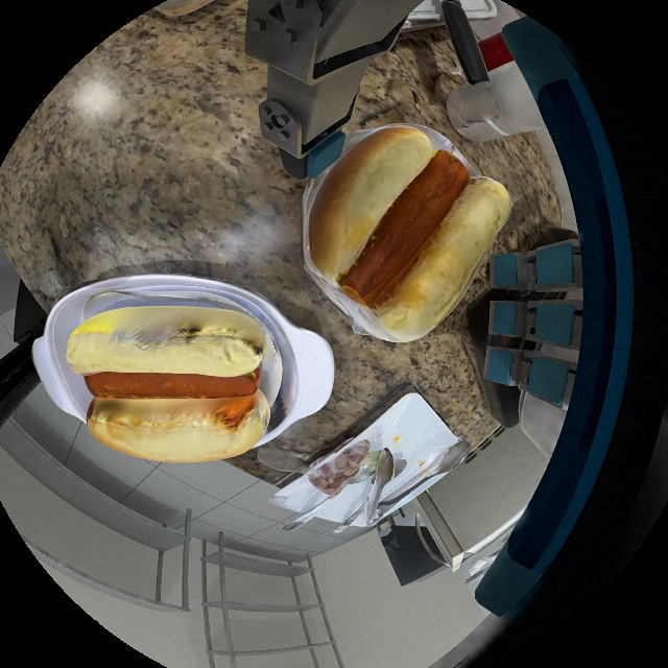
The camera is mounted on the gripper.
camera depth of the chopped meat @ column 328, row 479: 9.8 in.
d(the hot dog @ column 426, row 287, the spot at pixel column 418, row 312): 0.6 in.
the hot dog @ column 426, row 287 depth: 5.4 in.
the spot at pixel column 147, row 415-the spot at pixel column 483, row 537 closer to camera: The spot at pixel column 147, row 415.
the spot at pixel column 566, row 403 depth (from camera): 3.7 in.
